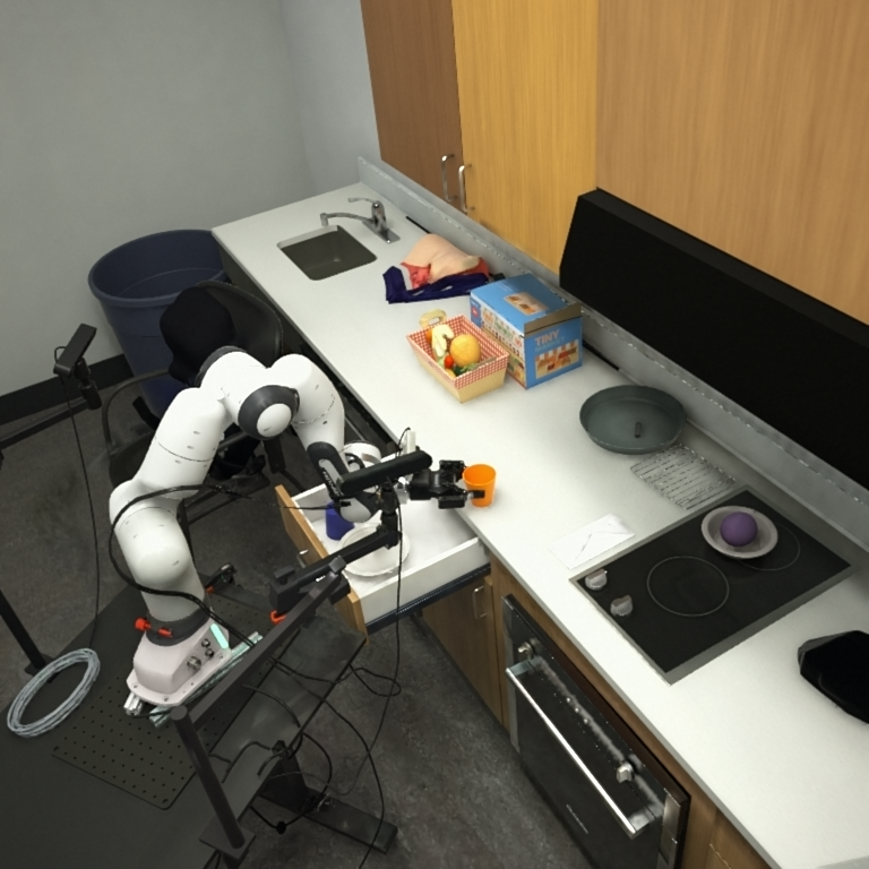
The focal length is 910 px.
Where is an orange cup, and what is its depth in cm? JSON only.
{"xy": [484, 479], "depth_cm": 208.6}
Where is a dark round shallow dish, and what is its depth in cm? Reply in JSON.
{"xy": [610, 415], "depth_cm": 228.3}
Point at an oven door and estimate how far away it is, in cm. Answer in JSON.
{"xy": [614, 810], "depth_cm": 179.2}
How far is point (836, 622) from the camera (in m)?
1.734
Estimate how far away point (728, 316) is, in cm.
137.5
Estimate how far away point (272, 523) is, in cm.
337.2
